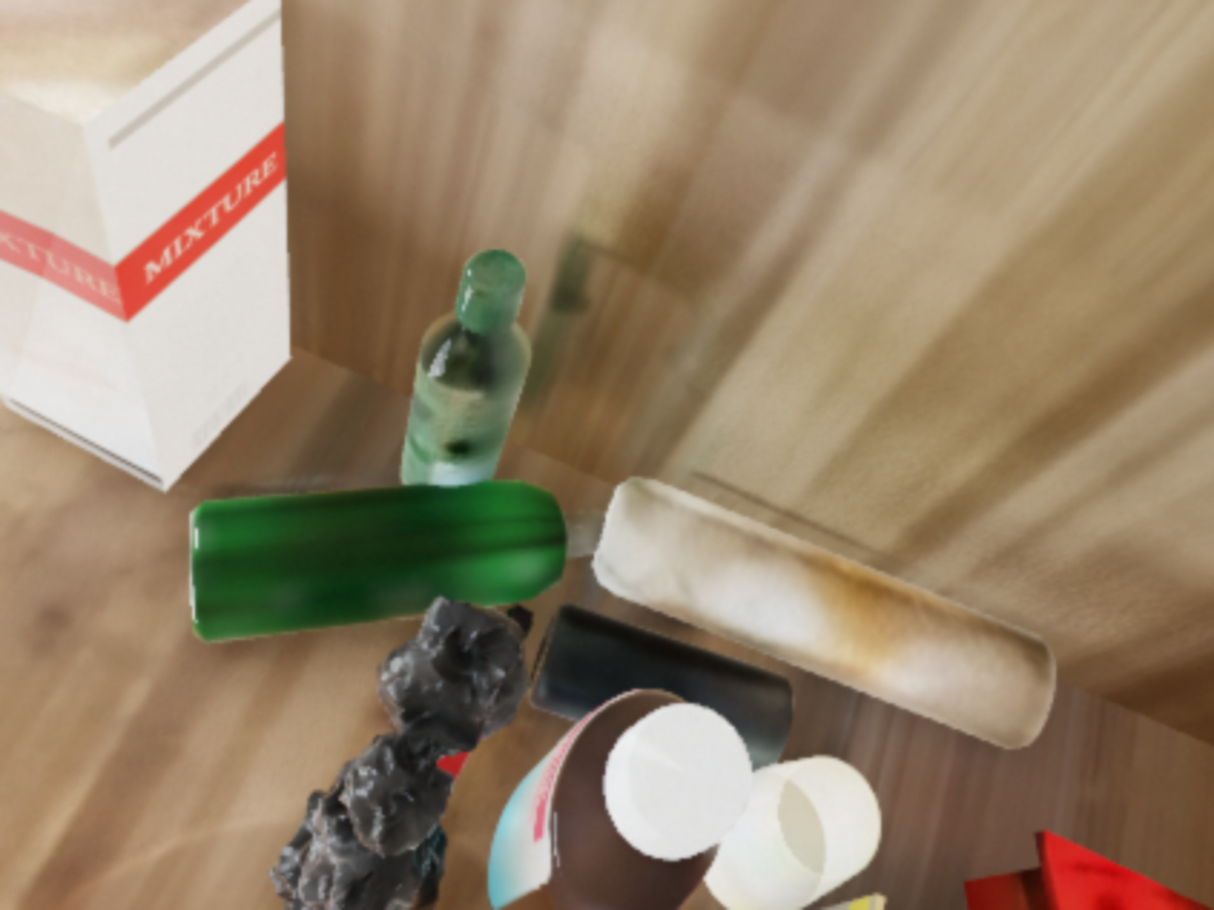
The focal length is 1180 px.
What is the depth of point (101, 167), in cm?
26.9
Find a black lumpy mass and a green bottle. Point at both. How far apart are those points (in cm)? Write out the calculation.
Black lumpy mass: at (340, 897), depth ≈ 29.4 cm
Green bottle: at (351, 564), depth ≈ 37.8 cm
Difference in the image plane ≈ 6.7 cm
Depth difference = 37.8 - 29.4 = 8.4 cm
Straight-line distance = √(difference in the image plane² + depth difference²) = √(6.7² + 8.4²) = 10.7 cm
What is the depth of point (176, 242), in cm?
31.9
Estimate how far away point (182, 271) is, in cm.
33.0
